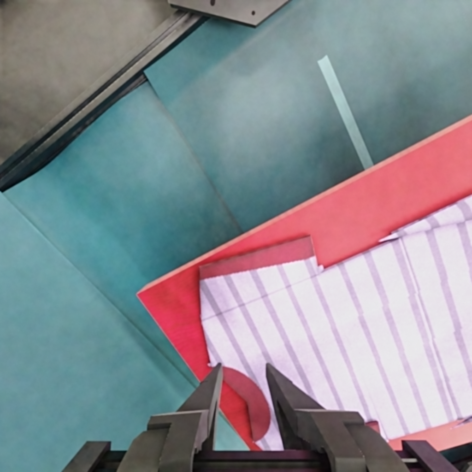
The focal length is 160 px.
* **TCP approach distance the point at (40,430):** 1.6cm
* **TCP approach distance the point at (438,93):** 1.8cm
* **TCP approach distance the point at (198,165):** 5.2cm
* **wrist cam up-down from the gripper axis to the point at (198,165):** Up by 22.5cm
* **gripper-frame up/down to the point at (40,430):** Down by 6.0cm
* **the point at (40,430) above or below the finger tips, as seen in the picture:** Below
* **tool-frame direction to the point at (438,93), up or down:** Up
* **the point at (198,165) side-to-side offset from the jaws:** Left by 5.9cm
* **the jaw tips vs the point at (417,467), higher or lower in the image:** Higher
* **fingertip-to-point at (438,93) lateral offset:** Right by 24.0cm
